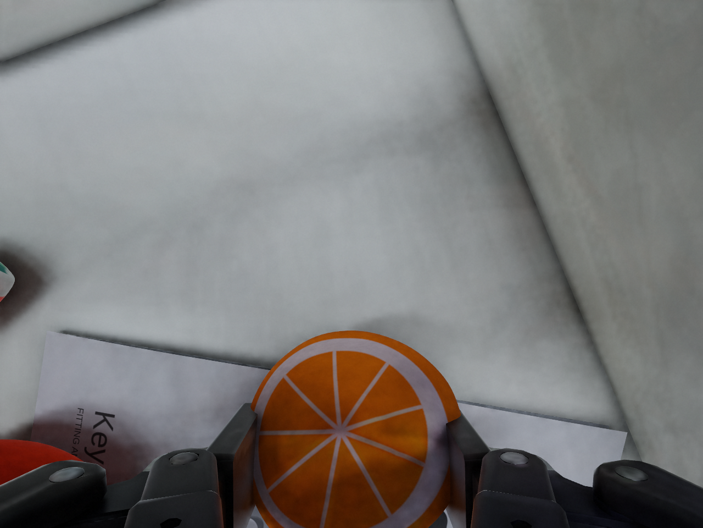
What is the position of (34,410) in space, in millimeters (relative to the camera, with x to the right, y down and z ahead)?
(-119, 55, 162)

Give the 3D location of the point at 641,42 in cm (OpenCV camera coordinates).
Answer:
(6.4, -4.9, 9.5)

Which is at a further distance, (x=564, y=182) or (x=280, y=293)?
(x=280, y=293)

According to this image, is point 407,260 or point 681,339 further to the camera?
point 407,260

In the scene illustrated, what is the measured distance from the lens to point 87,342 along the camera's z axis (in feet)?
0.510

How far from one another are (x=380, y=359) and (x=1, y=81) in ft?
0.588

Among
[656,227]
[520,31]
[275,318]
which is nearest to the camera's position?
[656,227]

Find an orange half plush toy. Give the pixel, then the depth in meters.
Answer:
(347,463), 0.099 meters

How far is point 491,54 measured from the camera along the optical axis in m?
0.157

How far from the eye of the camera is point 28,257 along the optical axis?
16.4 cm

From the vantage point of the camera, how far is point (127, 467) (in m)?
0.157

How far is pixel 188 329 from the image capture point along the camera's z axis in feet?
0.537

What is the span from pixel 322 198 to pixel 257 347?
0.204 ft

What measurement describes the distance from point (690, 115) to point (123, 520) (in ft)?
0.439

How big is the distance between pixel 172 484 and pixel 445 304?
0.117m

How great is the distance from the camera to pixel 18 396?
162 millimetres

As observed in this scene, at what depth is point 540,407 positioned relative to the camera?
0.165 meters

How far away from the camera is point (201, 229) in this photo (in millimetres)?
165
